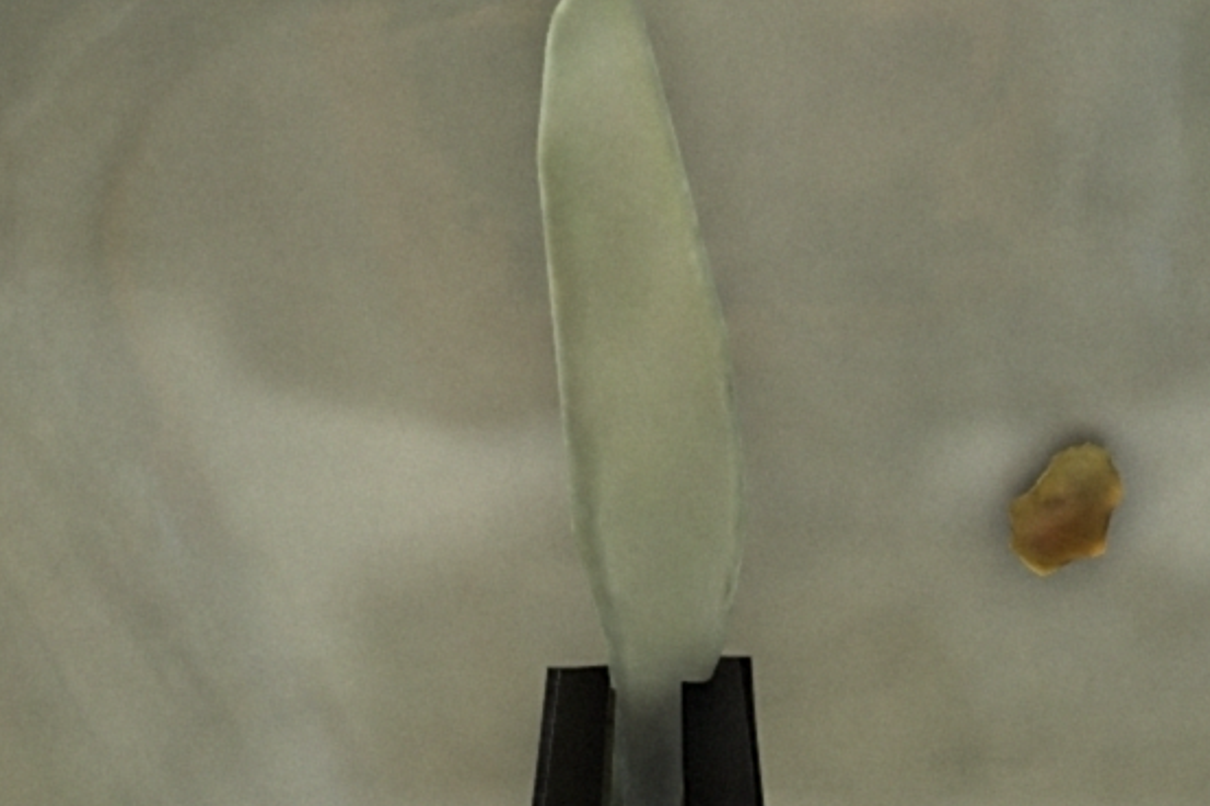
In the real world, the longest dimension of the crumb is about 1.9 centimetres.
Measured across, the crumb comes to 1.3 centimetres.
